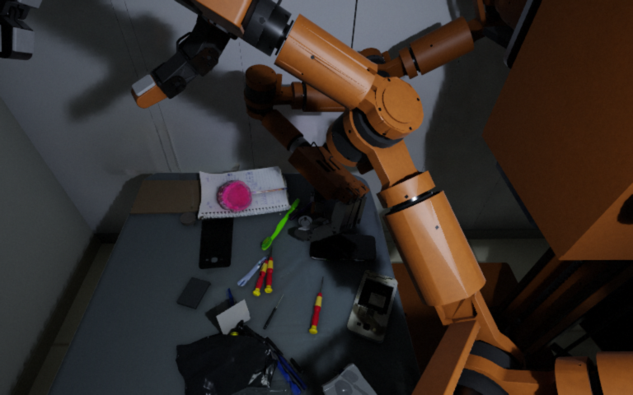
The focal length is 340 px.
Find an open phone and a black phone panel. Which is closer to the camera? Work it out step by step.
Open phone: at (378, 303), depth: about 69.8 cm
Black phone panel: at (222, 234), depth: about 80.9 cm
Depths: 69.8 < 80.9
Closer to the camera: open phone
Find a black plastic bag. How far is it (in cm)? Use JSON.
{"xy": [238, 355], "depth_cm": 58.0}
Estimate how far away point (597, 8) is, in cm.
41.5
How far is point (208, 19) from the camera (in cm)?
35.9
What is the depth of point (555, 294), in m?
0.860
